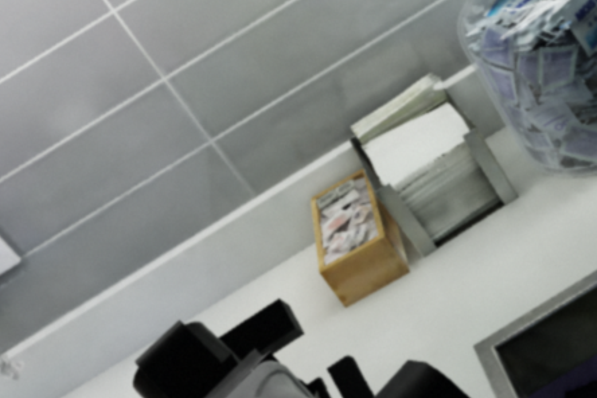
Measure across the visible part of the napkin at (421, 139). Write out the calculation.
Real size ≈ 12.2 cm
Opposite edges: (373, 167), (461, 117)
Apparent size = √((461 − 373)² + (167 − 117)²) = 101 px
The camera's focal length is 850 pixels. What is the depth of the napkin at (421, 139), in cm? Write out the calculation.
Distance from the camera = focal length × real size ÷ apparent size = 850 × 12.2 ÷ 101 = 102.7 cm
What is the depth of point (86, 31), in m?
1.02
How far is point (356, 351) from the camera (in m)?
0.94
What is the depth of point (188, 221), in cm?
114.2
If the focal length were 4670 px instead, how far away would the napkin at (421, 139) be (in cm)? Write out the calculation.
Distance from the camera = focal length × real size ÷ apparent size = 4670 × 12.2 ÷ 101 = 564.1 cm
